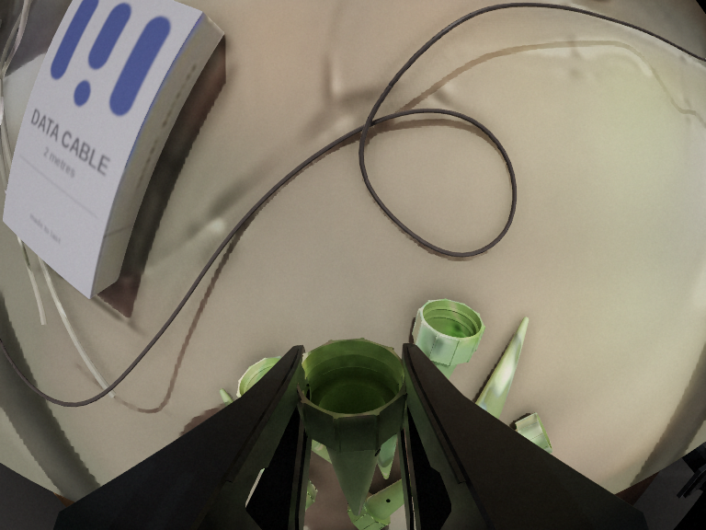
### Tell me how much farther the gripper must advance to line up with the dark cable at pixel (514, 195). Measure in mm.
Roughly 69 millimetres

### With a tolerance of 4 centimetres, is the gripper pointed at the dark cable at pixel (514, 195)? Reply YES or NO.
NO

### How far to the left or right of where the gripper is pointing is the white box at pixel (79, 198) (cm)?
12.3 centimetres to the left

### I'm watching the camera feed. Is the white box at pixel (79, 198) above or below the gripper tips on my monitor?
Above

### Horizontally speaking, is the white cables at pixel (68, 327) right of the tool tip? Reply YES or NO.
NO

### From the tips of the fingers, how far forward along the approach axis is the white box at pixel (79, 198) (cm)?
Roughly 4.0 centimetres

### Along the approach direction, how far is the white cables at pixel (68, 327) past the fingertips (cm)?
Roughly 4.3 centimetres

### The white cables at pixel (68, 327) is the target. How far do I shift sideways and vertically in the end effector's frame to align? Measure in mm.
176 millimetres to the left and 32 millimetres down

